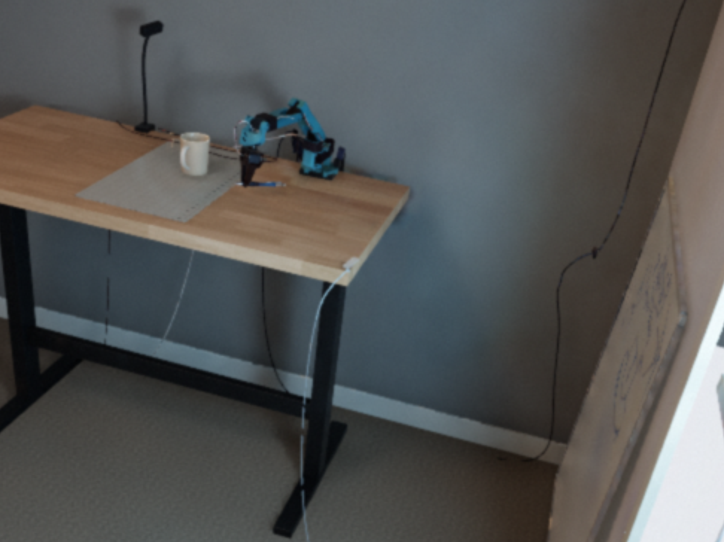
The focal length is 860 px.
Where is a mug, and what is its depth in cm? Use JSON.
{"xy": [192, 154], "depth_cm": 231.1}
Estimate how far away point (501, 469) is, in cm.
288.2
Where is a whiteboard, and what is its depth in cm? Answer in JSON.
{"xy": [635, 347], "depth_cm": 204.6}
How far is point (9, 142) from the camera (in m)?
2.400
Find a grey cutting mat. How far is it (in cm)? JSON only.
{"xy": [152, 176], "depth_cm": 231.2}
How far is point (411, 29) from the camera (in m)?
2.409
